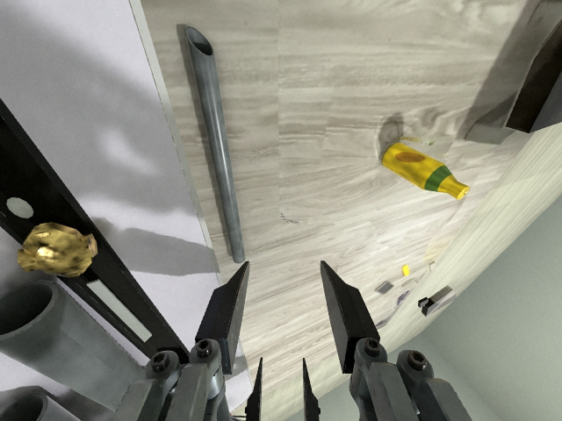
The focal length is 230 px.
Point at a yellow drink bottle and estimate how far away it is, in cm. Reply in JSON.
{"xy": [413, 168], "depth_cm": 45.0}
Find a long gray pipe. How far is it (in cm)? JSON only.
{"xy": [205, 53], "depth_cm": 26.0}
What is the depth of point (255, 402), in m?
0.218
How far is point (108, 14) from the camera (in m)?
0.056
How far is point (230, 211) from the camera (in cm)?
38.3
